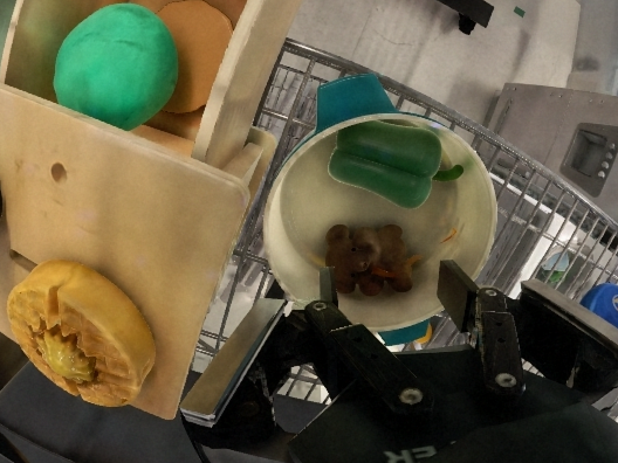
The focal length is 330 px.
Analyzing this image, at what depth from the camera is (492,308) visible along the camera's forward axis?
0.107 m

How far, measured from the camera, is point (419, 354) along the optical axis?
0.093m

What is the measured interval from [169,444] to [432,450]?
8.39 inches

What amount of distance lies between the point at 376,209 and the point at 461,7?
799 mm

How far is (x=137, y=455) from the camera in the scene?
17.1 cm

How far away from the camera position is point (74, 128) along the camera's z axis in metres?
0.092

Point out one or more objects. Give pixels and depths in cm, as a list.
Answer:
- brown toy (356,263): 20.0 cm
- green rounded toy (107,73): 10.4 cm
- green bell pepper (378,152): 16.3 cm

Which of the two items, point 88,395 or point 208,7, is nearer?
point 88,395

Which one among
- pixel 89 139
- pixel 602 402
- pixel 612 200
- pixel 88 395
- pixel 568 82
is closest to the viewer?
pixel 602 402

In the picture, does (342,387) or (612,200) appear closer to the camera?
(342,387)

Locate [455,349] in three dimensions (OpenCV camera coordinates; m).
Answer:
(0.047, 0.038, 0.094)

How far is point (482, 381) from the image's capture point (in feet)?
0.232

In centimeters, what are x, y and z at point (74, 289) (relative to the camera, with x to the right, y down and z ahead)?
(-8.8, 2.1, 10.1)

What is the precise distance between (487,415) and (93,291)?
0.441 feet

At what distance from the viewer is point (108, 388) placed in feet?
0.379

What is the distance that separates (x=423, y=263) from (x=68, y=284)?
209 millimetres

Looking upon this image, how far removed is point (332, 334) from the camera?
96 mm

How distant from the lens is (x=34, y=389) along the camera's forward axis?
0.569ft
